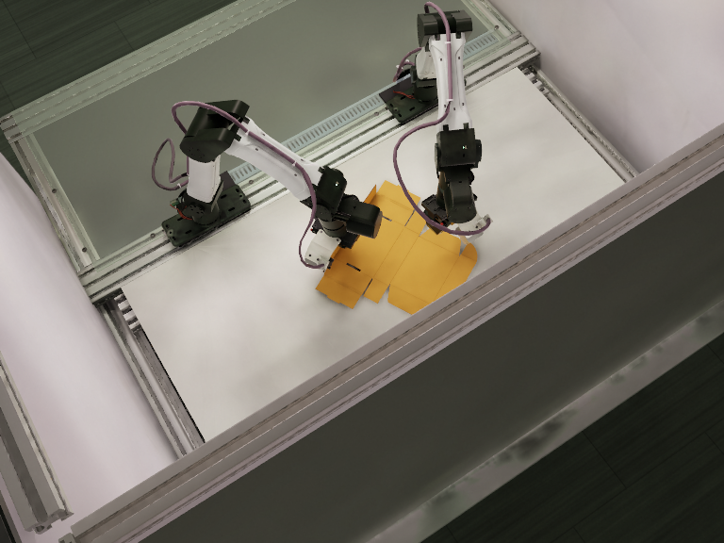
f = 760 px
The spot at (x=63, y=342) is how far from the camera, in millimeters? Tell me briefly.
The depth is 1149 millimetres.
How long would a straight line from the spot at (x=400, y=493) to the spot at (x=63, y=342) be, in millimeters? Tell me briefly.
Around 564 millimetres.
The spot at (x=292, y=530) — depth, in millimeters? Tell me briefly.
It's about 907 millimetres away.
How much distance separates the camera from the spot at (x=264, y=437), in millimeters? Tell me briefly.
604 millimetres or so.
